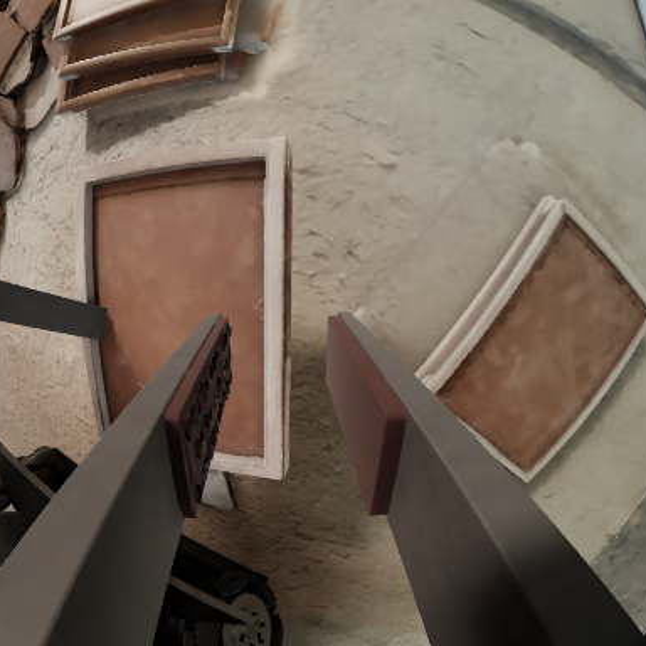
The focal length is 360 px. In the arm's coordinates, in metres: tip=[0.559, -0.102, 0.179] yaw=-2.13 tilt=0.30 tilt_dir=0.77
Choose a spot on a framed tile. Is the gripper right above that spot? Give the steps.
Framed tile: pixel (532, 399)
Where the gripper would land: (344, 288)
Offset right in the image ≈ 0.155 m
Offset up in the image ≈ -0.075 m
Image right, in the arm's axes = (cos(yaw), sin(yaw)) = (cos(-2.13), sin(-2.13)) = (-0.531, -0.848)
Image up, in the arm's axes = (-sin(yaw), cos(yaw)) = (0.848, -0.531)
Move = offset right * image right + offset up * image up = 0.155 * (-0.531, -0.848) + (-0.075) * (0.848, -0.531) = (-0.146, -0.092) m
Goal = tip + move = (0.559, -0.102) + (-0.146, -0.092) = (0.413, -0.194) m
Length of the move = sqrt((-0.146)^2 + (-0.092)^2) = 0.173 m
Lined up (within 0.02 m)? 0.173 >= 0.02, so no
